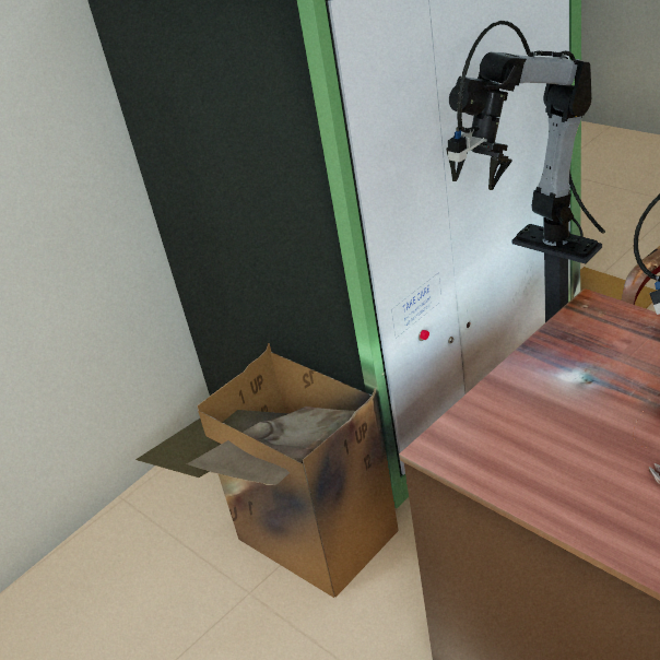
<question>Which is at less depth: the brown cardboard box seen at x=287, y=506 or the point at x=366, y=175? Tell me briefly.</question>
<answer>Going with the point at x=366, y=175.</answer>
<question>Which is at less depth: the white cabinet door seen at x=367, y=34 or the point at x=329, y=531? Tell me briefly.</question>
<answer>Going with the white cabinet door seen at x=367, y=34.</answer>
<question>Which is at less depth: the point at x=409, y=65 or the point at x=174, y=467? Tell me briefly.</question>
<answer>Going with the point at x=409, y=65.</answer>
<question>Give me the depth of the point at x=331, y=529. Measure in feet. Tell me briefly.</question>
<answer>Roughly 8.0 ft.</answer>
<question>I want to know how far the point at x=561, y=166 is from the camera. Measure in feet. Tell me briefly.</question>
<answer>I'd estimate 7.4 ft.</answer>
